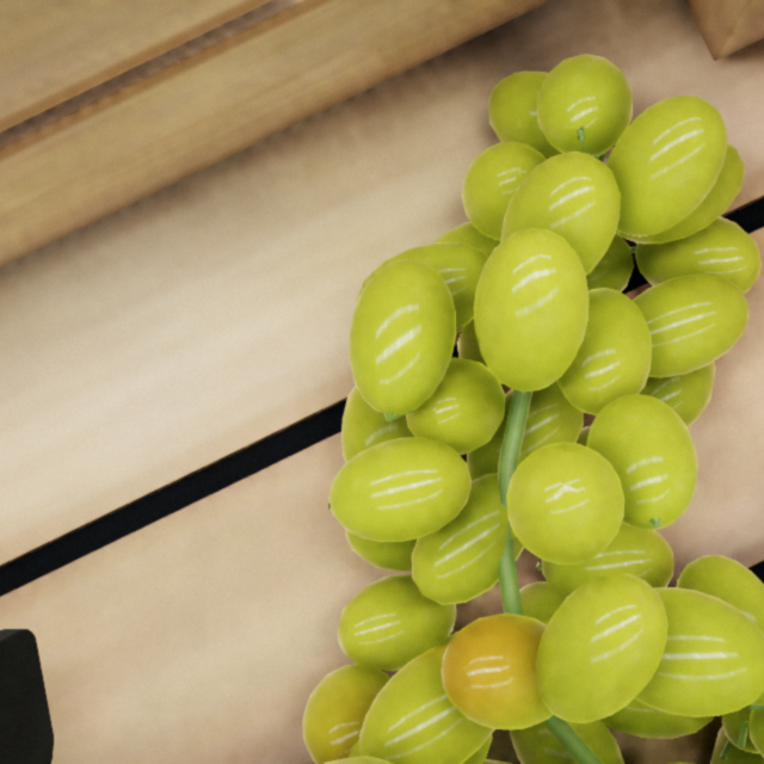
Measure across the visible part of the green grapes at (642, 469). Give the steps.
Real size ≈ 12.3 cm
Opposite edges: (642, 112), (642, 737)
Apparent size = 737 - 112 = 625 px
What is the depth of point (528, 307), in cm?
18.3
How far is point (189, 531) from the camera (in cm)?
25.5
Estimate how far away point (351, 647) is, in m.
0.227
